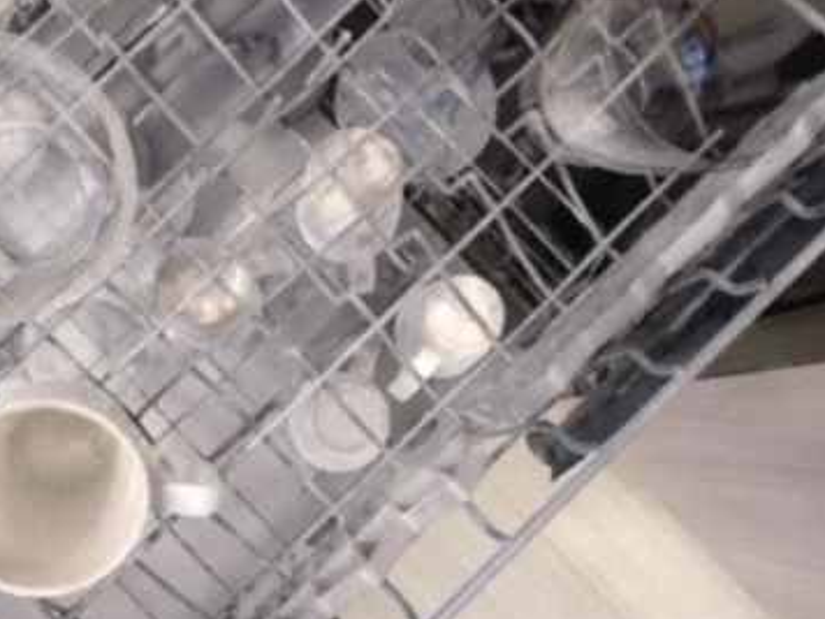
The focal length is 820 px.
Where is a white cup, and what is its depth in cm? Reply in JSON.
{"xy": [22, 518], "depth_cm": 34.7}
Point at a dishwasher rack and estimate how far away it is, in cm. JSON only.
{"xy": [256, 56], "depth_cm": 44.7}
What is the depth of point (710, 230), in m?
0.276
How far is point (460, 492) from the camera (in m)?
0.248
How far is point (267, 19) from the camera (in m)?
0.448
